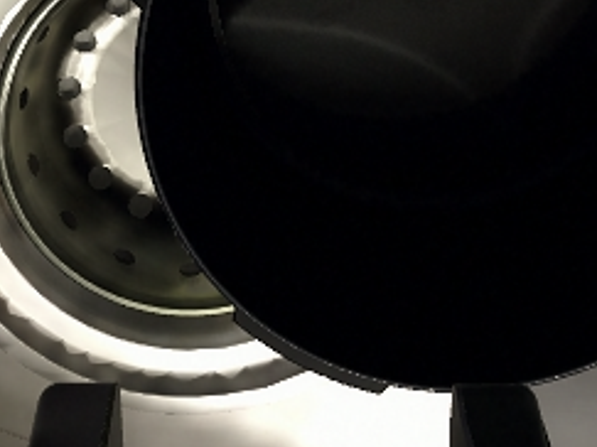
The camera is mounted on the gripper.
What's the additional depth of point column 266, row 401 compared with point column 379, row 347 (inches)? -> about 2.9 inches
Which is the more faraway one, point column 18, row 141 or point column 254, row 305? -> point column 18, row 141
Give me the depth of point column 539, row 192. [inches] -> about 15.4 inches
